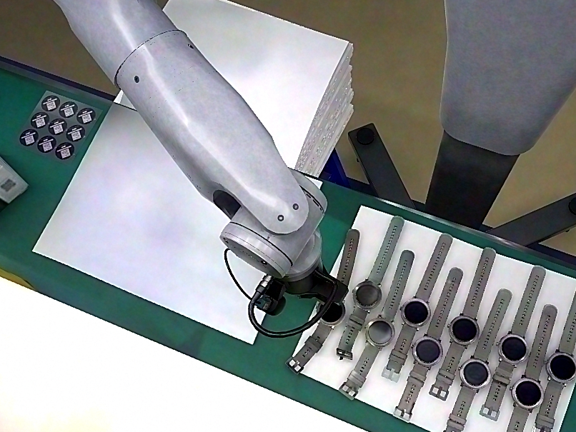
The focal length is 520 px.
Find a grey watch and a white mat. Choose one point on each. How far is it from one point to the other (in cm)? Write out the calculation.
Grey watch: pixel (469, 370), depth ≈ 78.1 cm
White mat: pixel (502, 275), depth ≈ 83.3 cm
Difference in the image plane ≈ 16.0 cm
Depth difference = 83.3 - 78.1 = 5.2 cm
Straight-line distance = √(difference in the image plane² + depth difference²) = √(16.0² + 5.2²) = 16.8 cm
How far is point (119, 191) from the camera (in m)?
0.905
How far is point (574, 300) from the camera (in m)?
0.814
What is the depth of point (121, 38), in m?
0.459
